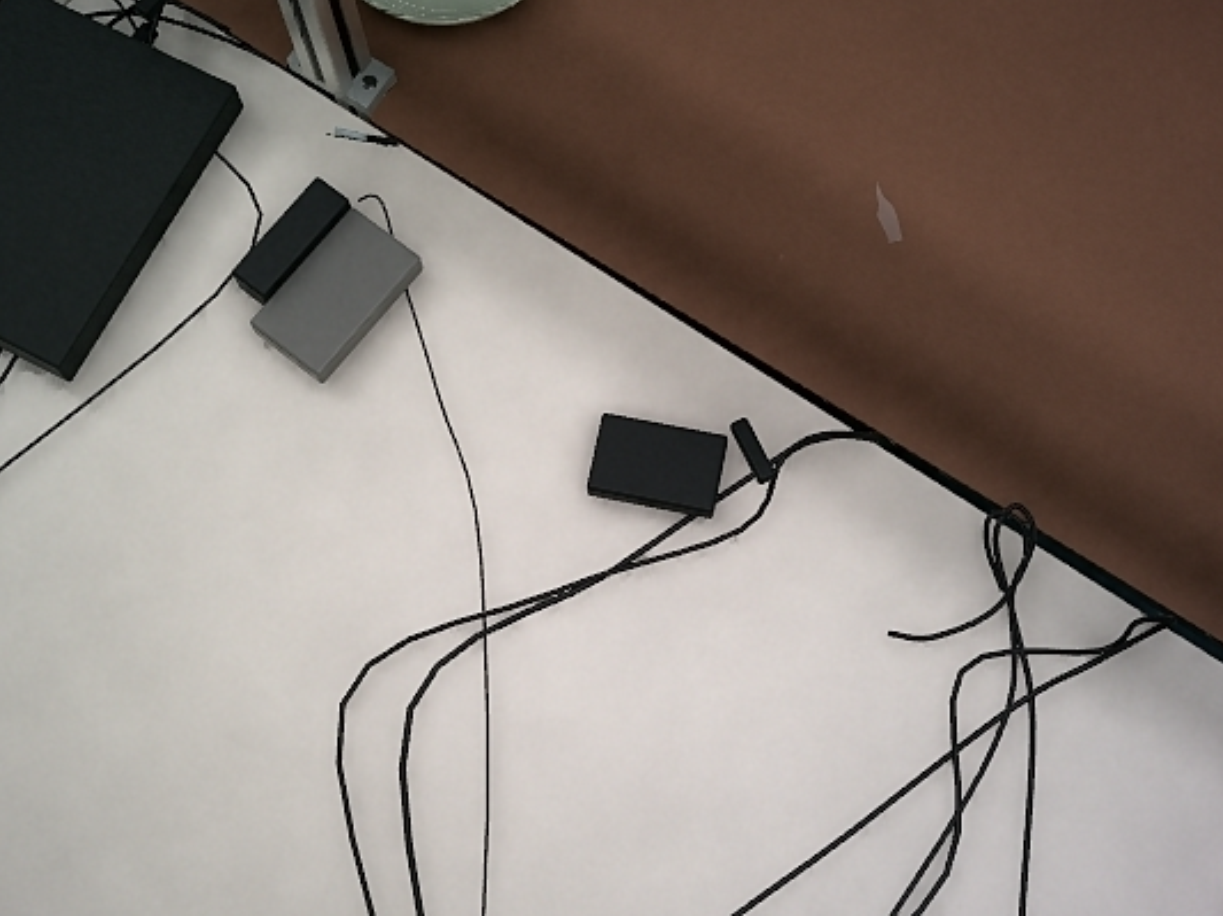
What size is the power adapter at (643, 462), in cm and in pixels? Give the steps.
Physical size ≈ 9.2 cm
Edges: (594, 453), (720, 477)
Size in pixels = √((720 − 594)² + (477 − 453)²) = 128 px
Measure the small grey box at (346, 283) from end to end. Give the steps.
Physical size ≈ 12.2 cm
Edges: (284, 355), (390, 234)
Size in pixels = √((390 − 284)² + (355 − 234)²) = 161 px
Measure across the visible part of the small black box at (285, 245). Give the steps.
Physical size ≈ 10.2 cm
Edges: (245, 291), (334, 190)
Size in pixels = √((334 − 245)² + (291 − 190)²) = 135 px
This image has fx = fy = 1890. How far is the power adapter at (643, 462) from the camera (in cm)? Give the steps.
Distance from the camera = focal length × physical size ÷ size in pixels = 1890 × 9.2 ÷ 128 = 135.8 cm
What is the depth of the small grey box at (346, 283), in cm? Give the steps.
Distance from the camera = focal length × physical size ÷ size in pixels = 1890 × 12.2 ÷ 161 = 143.2 cm
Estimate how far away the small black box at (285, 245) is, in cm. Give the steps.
Distance from the camera = focal length × physical size ÷ size in pixels = 1890 × 10.2 ÷ 135 = 142.8 cm
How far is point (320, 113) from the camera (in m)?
1.481
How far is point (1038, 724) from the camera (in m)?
1.315
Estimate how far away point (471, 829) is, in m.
1.311
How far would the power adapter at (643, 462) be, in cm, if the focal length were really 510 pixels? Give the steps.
Distance from the camera = focal length × physical size ÷ size in pixels = 510 × 9.2 ÷ 128 = 36.7 cm
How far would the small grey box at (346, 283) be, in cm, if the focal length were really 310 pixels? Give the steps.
Distance from the camera = focal length × physical size ÷ size in pixels = 310 × 12.2 ÷ 161 = 23.5 cm
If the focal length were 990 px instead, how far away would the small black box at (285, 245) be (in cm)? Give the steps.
Distance from the camera = focal length × physical size ÷ size in pixels = 990 × 10.2 ÷ 135 = 74.8 cm
